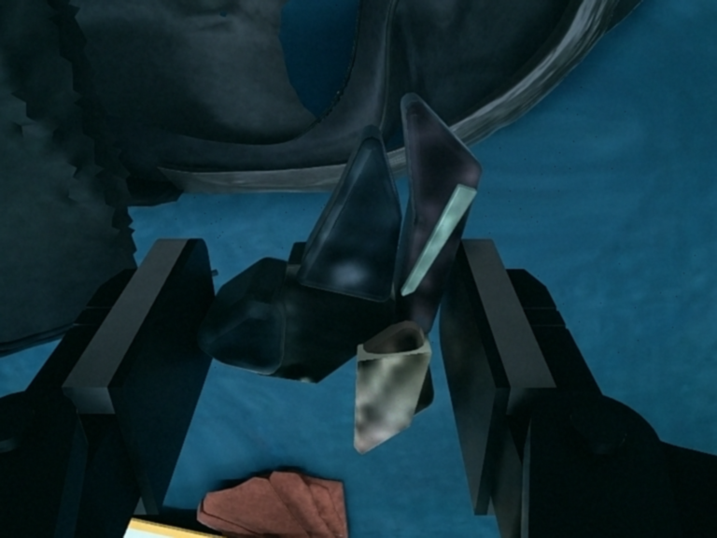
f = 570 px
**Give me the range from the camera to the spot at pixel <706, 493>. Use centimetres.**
5.5 centimeters

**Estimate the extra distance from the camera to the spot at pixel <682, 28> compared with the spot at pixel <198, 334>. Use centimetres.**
11.0 centimeters

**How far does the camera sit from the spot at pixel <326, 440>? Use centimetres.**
34.0 centimeters

